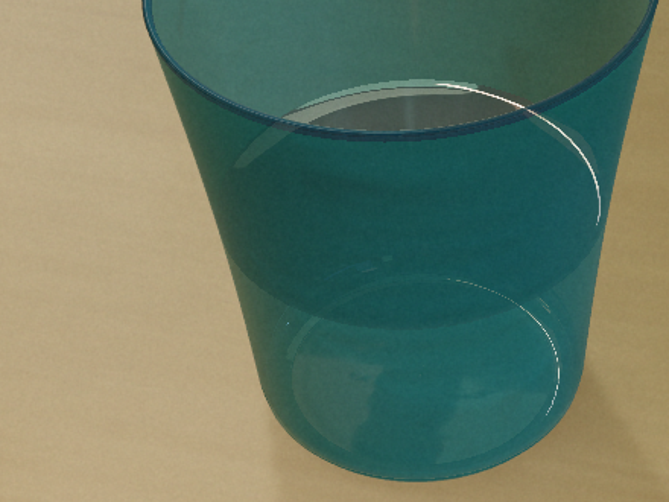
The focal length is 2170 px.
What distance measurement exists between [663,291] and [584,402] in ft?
0.10

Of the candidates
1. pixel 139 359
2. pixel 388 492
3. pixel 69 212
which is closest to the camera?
pixel 388 492

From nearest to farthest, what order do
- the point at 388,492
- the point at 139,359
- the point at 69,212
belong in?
the point at 388,492, the point at 139,359, the point at 69,212

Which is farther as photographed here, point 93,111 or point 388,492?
point 93,111

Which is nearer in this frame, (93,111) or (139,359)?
(139,359)

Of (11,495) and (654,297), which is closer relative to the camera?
(11,495)

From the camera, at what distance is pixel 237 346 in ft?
1.26

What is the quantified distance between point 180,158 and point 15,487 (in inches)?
3.51

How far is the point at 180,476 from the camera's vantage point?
14.26 inches

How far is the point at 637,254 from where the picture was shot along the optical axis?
0.40 meters

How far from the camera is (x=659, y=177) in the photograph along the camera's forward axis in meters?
0.41

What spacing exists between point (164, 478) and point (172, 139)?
9.2 centimetres

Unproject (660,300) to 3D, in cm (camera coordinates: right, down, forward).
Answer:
(5.8, 0.9, 38.7)

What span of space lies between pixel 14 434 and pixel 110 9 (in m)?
0.13

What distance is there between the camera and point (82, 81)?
449mm

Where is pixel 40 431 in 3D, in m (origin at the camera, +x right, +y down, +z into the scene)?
(-0.050, 0.031, 0.373)

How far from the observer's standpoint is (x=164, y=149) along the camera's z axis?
1.409ft

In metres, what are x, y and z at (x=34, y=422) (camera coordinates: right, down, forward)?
(-0.052, 0.029, 0.374)

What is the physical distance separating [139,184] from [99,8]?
63mm

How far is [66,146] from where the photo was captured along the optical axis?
432 millimetres

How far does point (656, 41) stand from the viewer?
0.45 metres

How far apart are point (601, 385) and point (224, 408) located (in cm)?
6.5

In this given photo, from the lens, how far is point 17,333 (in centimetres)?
39.2
